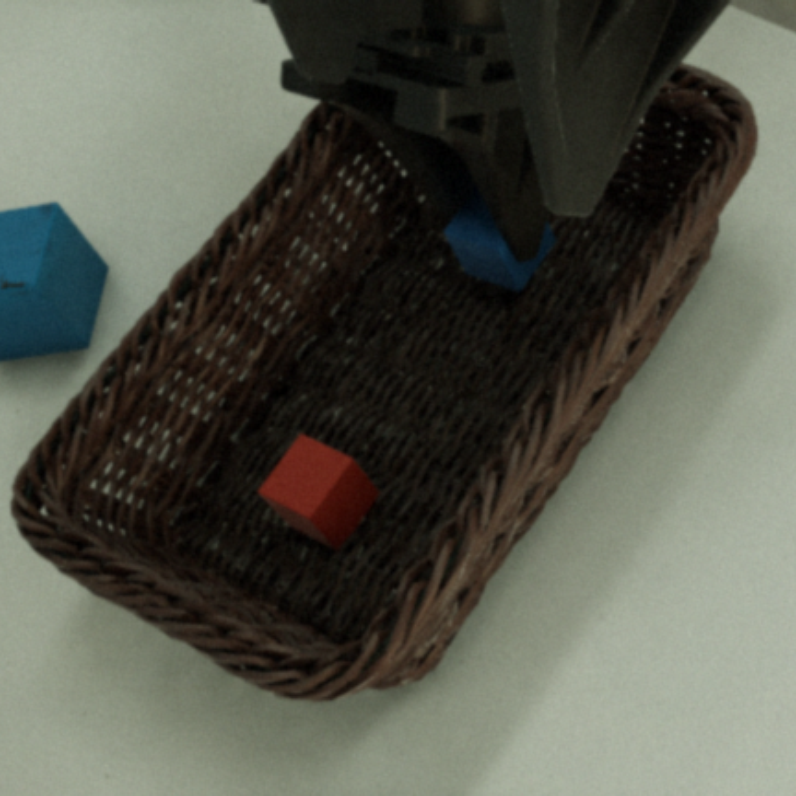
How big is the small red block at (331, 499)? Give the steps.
Actual size ≈ 3.9 cm
Edges: (280, 461), (360, 521)
Apparent size = sqrt((360 - 280)^2 + (521 - 461)^2) = 100 px
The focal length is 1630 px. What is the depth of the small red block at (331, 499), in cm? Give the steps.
Depth = focal length * actual size / apparent size = 1630 * 3.9 / 100 = 63.6 cm
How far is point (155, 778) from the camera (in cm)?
62.6
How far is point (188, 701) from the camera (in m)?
0.642
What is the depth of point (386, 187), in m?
0.730
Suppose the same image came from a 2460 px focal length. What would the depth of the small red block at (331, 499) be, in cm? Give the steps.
Depth = focal length * actual size / apparent size = 2460 * 3.9 / 100 = 95.9 cm
